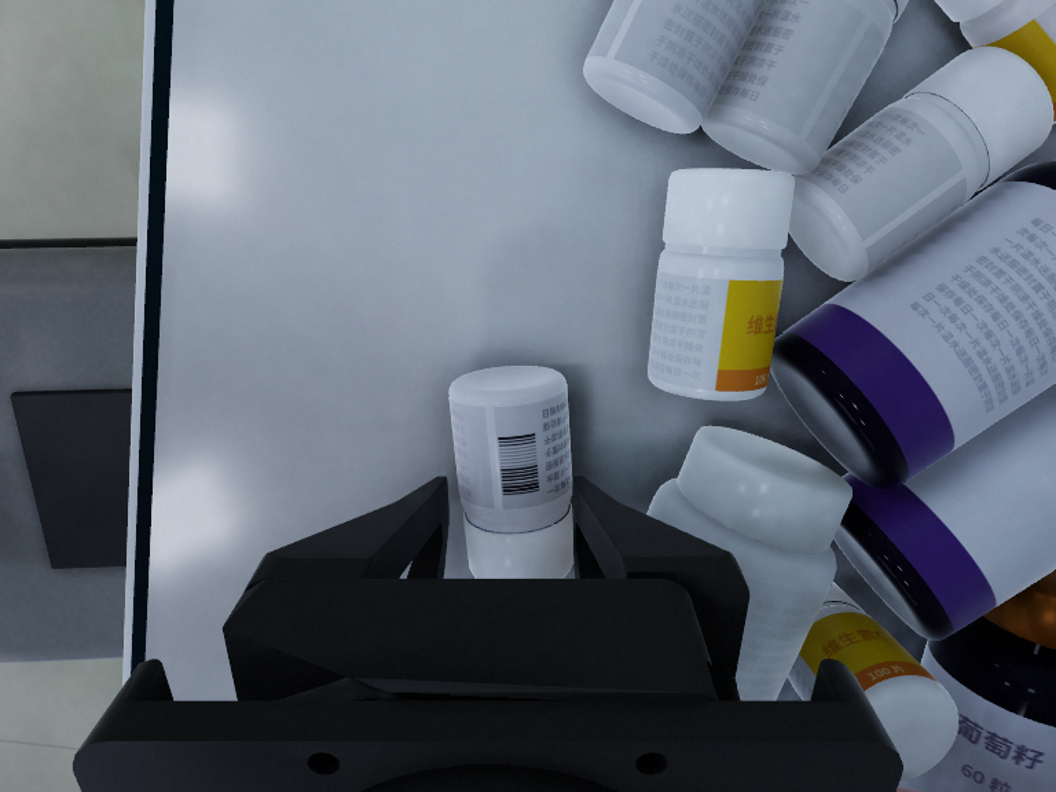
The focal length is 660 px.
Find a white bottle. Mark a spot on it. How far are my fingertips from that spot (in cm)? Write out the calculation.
Where the fingertips would meet: pixel (510, 496), depth ~ 18.5 cm
White bottle: pixel (520, 480), depth ~ 16.0 cm
Ahead = object depth - fingertip depth = 16.0 - 18.5 = -2.5 cm
Right of the fingertips ~ 0.3 cm
Down from the fingertips ~ -0.8 cm
Distance = sqrt(ahead**2 + right**2 + down**2) = sqrt((-2.5)**2 + 0.3**2 + (-0.8)**2) = 2.6 cm
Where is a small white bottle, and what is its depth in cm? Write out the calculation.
Location: (931, 176)
Opposite edges: (848, 134), (922, 234)
Apparent size = sqrt((922 - 848)**2 + (234 - 134)**2) = 124 px
True size ~ 2.9 cm
Distance = focal length * true size / apparent size = 660 * 2.9 / 124 = 15.4 cm
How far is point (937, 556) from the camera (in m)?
0.159
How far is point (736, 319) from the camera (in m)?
0.153
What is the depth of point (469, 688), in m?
0.086
